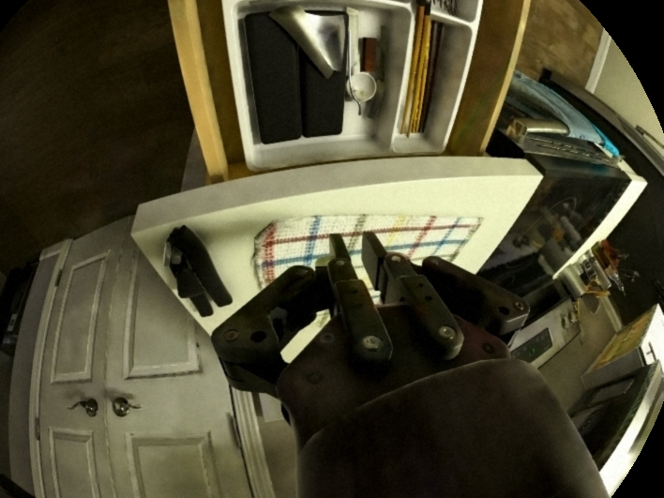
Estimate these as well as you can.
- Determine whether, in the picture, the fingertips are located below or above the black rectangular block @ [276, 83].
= below
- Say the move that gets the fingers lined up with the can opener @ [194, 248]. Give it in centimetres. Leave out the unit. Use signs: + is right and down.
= (-11.7, 1.3)
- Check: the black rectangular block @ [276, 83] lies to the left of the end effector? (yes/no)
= yes
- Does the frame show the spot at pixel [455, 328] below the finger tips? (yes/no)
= yes
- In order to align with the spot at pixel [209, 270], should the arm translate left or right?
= left
